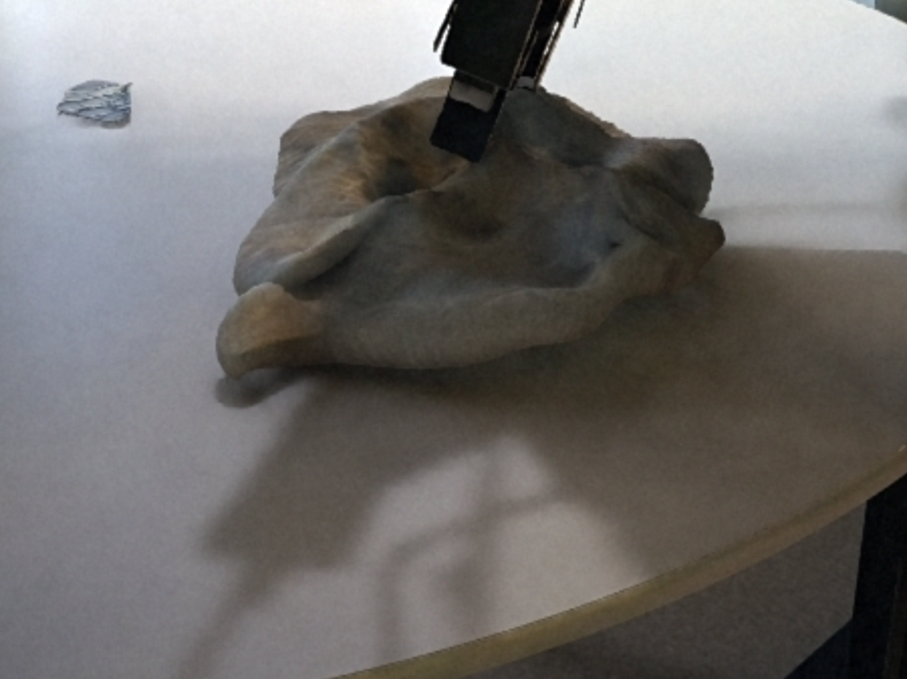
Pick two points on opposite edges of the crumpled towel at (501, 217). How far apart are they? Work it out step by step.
Physical size ≈ 18.8 cm
Opposite edges: (248, 233), (705, 206)
Apparent size = √((705 − 248)² + (233 − 206)²) = 458 px
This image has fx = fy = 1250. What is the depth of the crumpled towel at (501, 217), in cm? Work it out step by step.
Distance = focal length × physical size ÷ apparent size = 1250 × 18.8 ÷ 458 = 51.3 cm
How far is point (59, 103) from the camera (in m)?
0.683
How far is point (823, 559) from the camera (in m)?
2.020
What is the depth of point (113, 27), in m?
0.817
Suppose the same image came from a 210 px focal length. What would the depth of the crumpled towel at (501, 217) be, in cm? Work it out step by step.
Distance = focal length × physical size ÷ apparent size = 210 × 18.8 ÷ 458 = 8.6 cm
